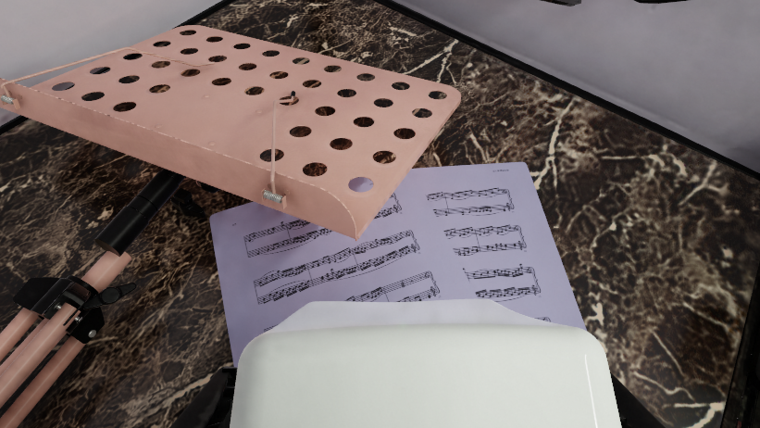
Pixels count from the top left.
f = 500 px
Suppose you drive the end effector forward by 80cm. Would you still come up short of the pink music stand at pixel (210, 121)?
Options: No | Yes
No
Which side of the fingers is the pink music stand at pixel (210, 121) on, and how far over?
Options: left by 17cm | right by 17cm
left by 17cm
